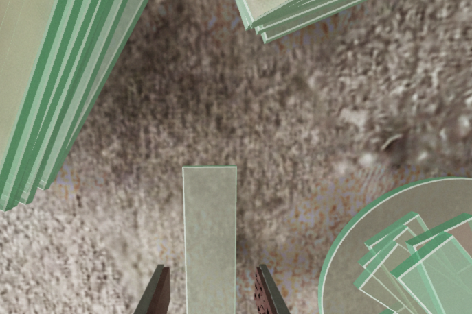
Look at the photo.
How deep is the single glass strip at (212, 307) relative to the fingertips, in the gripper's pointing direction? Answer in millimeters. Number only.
11

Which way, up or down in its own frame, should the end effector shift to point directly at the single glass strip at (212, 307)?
down

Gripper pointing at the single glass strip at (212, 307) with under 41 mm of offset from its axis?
yes

